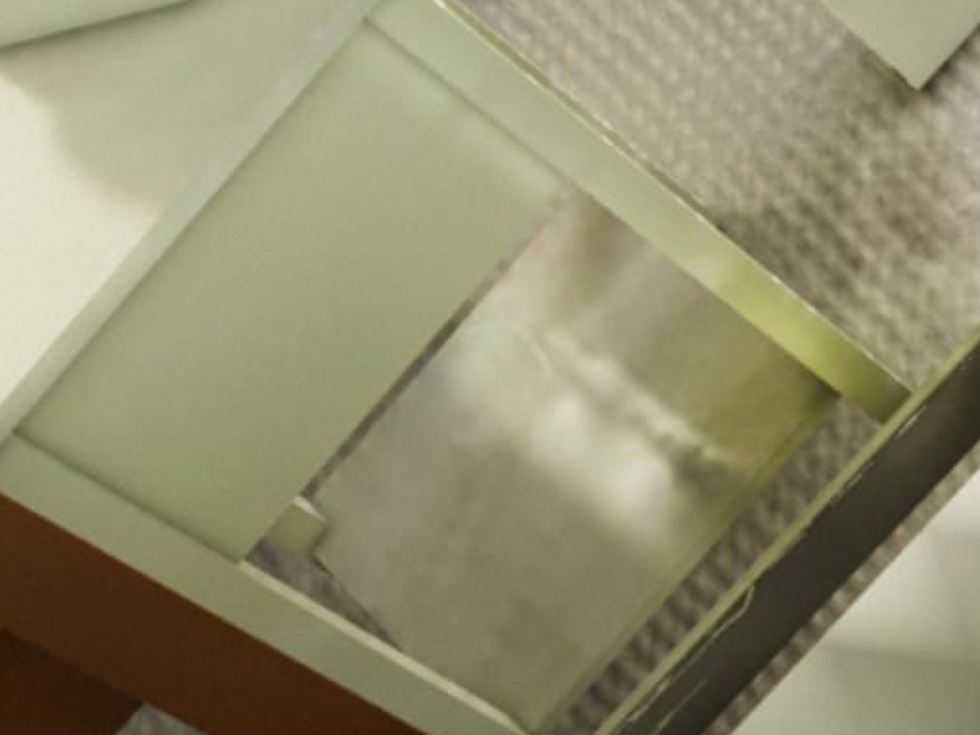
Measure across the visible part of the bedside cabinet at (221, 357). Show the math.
Physical span ≈ 36.4 cm
Edges: (65, 527), (511, 44)
Apparent span = √((511 − 65)² + (527 − 44)²) = 657 px
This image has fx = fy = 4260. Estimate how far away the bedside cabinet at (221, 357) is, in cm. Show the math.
Distance from the camera = focal length × physical span ÷ apparent span = 4260 × 36.4 ÷ 657 = 236.0 cm
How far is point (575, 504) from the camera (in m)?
2.773
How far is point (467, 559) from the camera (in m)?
2.801
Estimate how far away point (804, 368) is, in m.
2.718
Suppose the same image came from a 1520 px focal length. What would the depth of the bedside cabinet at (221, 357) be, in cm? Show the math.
Distance from the camera = focal length × physical span ÷ apparent span = 1520 × 36.4 ÷ 657 = 84.2 cm
